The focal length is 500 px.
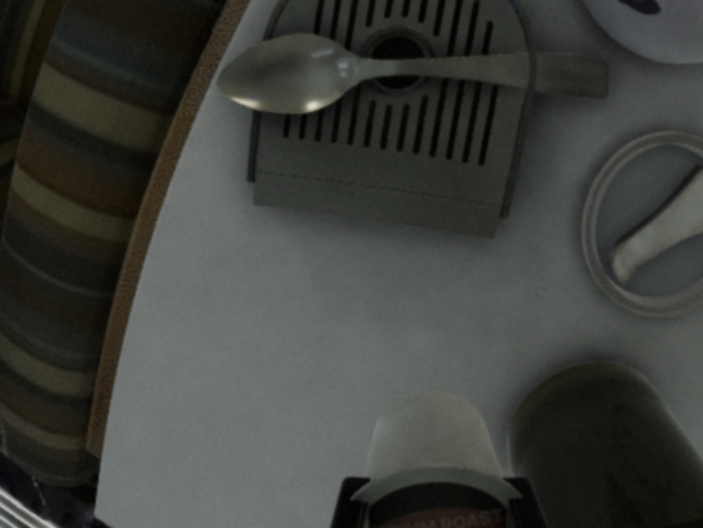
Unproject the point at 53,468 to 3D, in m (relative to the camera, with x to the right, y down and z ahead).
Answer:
(-0.279, 0.173, 0.374)

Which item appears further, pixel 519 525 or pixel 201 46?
pixel 201 46

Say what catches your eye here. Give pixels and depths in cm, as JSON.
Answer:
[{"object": "coffee pod", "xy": [445, 443], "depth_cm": 11.7}, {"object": "silver spoon", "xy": [271, 74], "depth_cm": 18.3}]

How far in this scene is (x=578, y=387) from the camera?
0.695 ft

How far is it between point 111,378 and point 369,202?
0.234 metres

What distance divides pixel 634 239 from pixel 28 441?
47.8 centimetres

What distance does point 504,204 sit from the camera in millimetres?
189

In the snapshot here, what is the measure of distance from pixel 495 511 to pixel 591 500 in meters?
0.078

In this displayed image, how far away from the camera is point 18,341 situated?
331 mm

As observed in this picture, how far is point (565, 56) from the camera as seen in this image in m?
0.171

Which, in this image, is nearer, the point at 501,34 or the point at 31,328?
the point at 501,34

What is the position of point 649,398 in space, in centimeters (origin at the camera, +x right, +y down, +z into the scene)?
(13.8, 6.1, 19.6)

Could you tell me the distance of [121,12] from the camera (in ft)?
0.826

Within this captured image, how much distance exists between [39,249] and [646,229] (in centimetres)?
36.9

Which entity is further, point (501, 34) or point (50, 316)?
point (50, 316)

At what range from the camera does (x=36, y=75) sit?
18.06 inches

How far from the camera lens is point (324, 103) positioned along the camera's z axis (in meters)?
0.182

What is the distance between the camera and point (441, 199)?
193 mm
